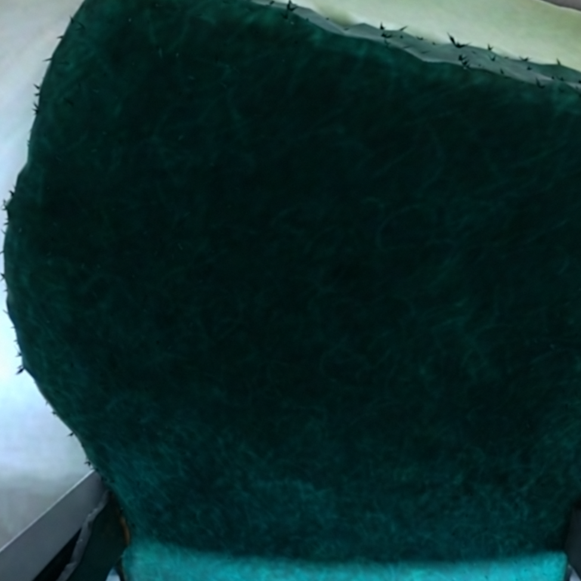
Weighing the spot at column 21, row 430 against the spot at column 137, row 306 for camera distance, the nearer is the spot at column 137, row 306.
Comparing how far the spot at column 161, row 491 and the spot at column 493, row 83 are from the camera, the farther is the spot at column 161, row 491.
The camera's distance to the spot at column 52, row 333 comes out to 0.069 m.
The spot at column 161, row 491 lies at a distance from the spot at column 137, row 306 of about 0.025 m.
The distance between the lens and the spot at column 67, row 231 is 0.062 m.
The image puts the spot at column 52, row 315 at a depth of 0.068 m.
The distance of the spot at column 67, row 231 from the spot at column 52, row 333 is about 0.012 m.
